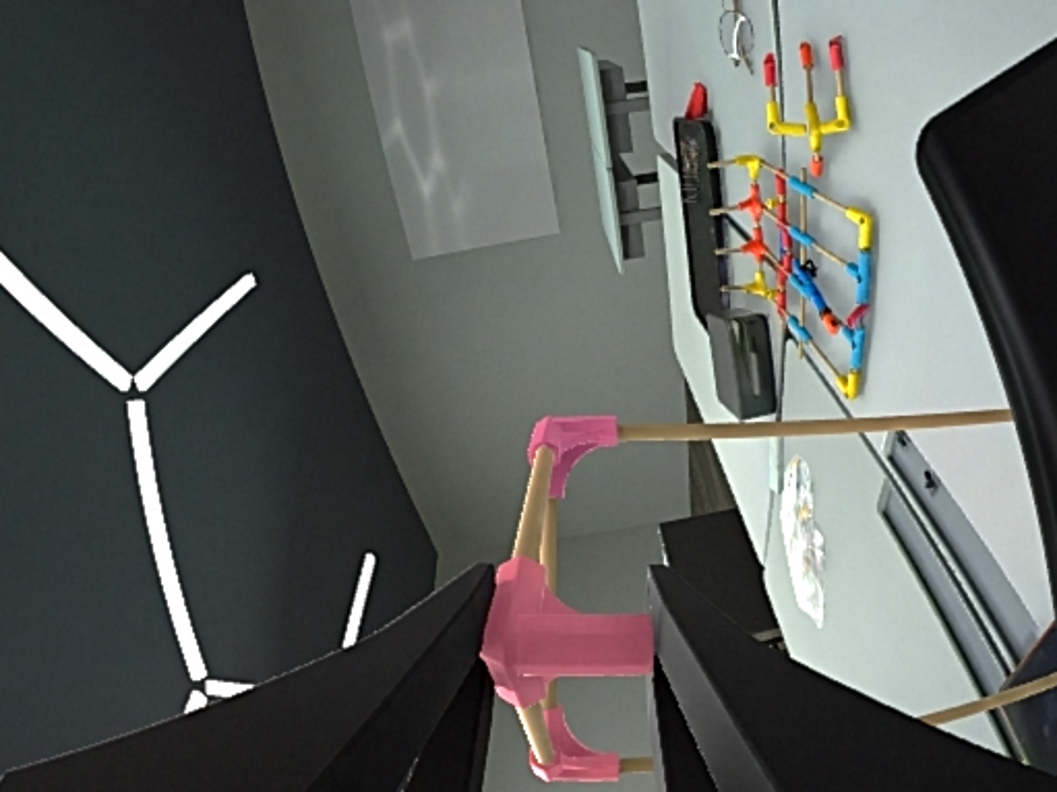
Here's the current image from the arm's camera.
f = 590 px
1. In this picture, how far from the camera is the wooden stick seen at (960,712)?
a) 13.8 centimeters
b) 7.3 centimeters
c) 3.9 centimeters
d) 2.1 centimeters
a
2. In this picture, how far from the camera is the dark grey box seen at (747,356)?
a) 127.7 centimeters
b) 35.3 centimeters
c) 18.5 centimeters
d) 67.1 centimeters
d
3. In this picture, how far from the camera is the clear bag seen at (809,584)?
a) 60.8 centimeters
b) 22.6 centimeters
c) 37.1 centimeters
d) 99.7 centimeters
a
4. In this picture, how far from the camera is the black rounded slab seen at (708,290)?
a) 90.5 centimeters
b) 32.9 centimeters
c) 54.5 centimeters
a
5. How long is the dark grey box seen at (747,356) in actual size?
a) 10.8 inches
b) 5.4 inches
b
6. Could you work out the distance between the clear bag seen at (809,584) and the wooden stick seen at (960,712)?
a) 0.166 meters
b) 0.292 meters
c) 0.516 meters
c
